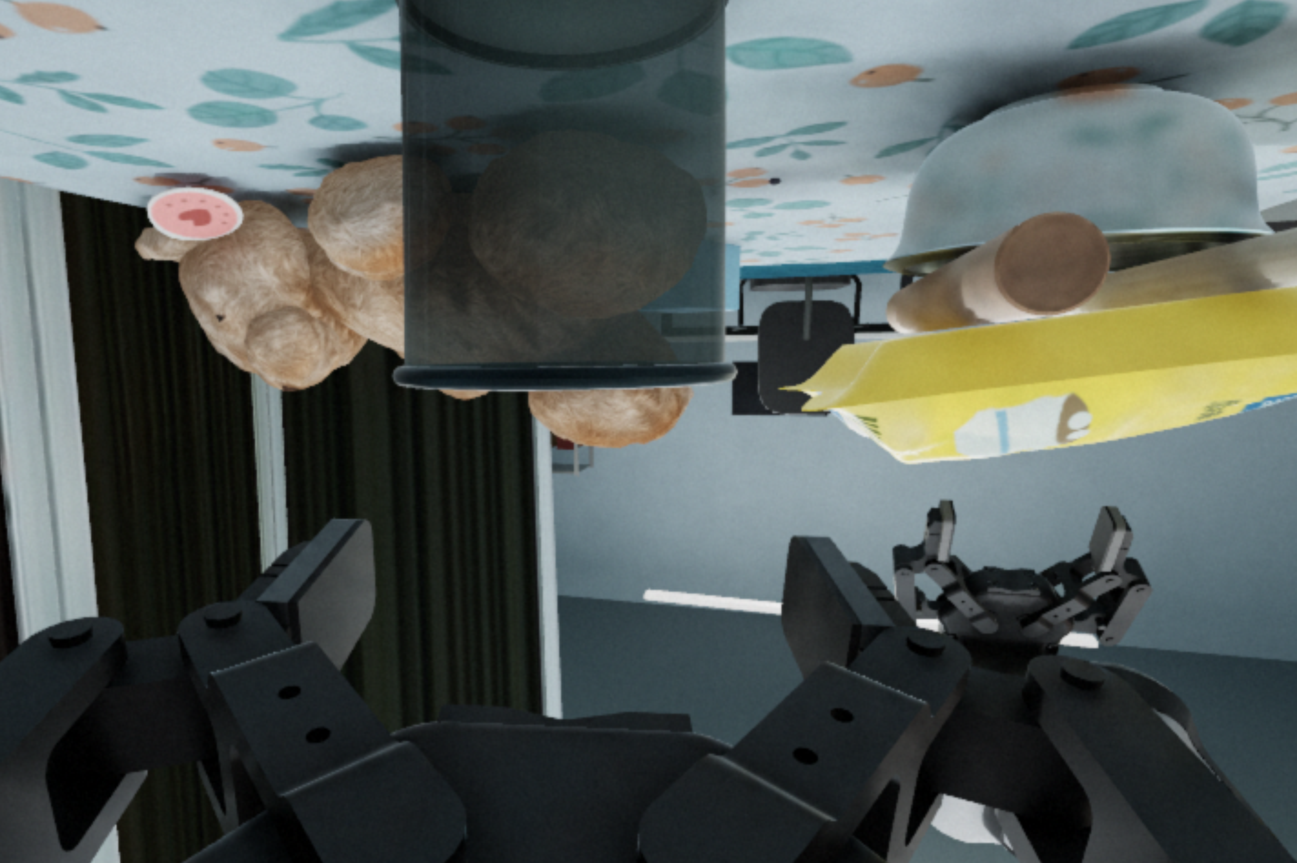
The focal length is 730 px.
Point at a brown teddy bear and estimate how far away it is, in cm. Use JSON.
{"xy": [237, 275], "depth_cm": 42.3}
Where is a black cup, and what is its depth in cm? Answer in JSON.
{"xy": [622, 22], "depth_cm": 14.8}
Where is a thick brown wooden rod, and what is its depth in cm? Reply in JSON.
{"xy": [1044, 275], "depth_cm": 19.4}
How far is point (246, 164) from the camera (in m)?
0.368
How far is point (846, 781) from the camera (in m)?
0.071
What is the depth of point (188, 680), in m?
0.101
